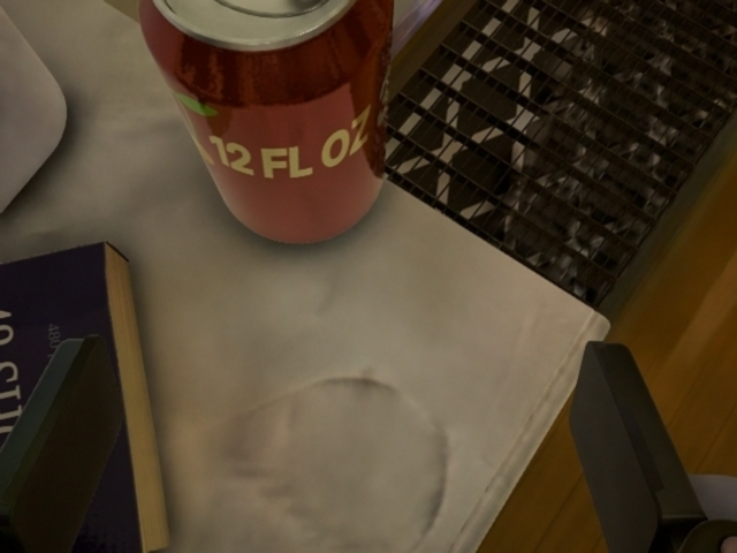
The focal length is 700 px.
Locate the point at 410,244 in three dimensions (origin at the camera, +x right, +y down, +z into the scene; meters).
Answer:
(0.016, -0.012, 0.269)

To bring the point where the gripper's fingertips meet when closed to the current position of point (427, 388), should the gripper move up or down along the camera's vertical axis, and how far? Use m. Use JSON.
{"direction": "down", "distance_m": 0.030}

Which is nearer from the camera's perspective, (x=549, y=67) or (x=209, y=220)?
(x=209, y=220)

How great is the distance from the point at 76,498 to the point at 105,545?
11.1cm

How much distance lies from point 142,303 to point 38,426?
163mm

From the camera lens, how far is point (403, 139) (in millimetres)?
1019

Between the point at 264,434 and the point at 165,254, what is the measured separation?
7.9 cm

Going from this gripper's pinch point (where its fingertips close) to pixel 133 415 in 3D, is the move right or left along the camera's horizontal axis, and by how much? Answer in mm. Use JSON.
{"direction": "left", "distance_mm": 73}

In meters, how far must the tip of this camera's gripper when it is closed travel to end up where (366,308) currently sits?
0.12

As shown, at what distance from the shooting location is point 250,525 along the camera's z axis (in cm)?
24.0

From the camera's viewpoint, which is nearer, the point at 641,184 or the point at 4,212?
the point at 4,212

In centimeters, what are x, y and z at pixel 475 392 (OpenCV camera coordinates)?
(3.9, 4.2, 25.3)

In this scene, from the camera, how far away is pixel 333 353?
257 millimetres

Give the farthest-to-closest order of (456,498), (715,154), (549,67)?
(549,67) > (715,154) > (456,498)

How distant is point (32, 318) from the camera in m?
0.23

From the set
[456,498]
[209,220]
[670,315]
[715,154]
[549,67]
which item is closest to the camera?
[456,498]

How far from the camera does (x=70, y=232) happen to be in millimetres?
271

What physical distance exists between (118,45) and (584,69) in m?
0.92

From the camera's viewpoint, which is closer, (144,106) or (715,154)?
(144,106)

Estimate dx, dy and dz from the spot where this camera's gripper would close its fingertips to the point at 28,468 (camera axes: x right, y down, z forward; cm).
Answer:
(-4.3, 1.6, -4.1)

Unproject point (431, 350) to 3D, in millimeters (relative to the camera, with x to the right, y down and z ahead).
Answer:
(23, 27, 257)

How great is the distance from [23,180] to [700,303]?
2.953 feet

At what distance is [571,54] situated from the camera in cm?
106.7

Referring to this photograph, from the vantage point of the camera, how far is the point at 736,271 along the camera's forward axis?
3.154 feet

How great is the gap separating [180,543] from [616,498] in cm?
17.5

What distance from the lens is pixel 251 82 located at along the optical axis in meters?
0.16

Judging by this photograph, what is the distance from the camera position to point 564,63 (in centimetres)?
109.0
